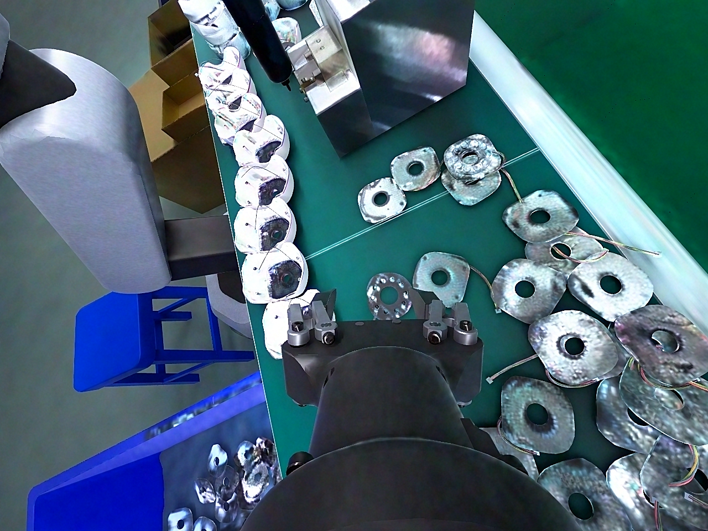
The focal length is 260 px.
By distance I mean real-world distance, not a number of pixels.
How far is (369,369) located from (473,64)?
0.434m

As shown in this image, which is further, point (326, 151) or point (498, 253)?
point (326, 151)

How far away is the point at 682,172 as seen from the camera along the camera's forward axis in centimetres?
25.3

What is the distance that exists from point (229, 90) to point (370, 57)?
326 mm

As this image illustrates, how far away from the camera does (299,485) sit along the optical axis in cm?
4.2

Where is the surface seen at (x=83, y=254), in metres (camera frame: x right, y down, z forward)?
(-0.521, -0.021, 0.500)

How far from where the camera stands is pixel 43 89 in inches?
12.34

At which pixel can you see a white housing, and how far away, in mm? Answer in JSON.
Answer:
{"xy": [264, 272], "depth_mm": 359}

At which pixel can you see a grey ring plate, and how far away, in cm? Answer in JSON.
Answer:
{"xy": [452, 261], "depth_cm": 28.8}

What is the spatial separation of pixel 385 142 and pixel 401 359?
0.343m

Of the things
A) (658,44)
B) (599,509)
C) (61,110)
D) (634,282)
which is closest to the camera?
(599,509)

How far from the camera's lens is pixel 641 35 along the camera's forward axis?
0.297 m

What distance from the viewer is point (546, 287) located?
252 millimetres

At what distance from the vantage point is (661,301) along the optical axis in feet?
0.759

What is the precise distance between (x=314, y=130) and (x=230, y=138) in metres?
0.129

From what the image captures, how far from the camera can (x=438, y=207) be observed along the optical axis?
31.6 cm

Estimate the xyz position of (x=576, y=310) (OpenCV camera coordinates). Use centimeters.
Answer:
(21.5, 4.3, 25.0)

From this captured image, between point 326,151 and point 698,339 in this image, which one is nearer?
point 698,339

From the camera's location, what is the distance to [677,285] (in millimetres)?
231
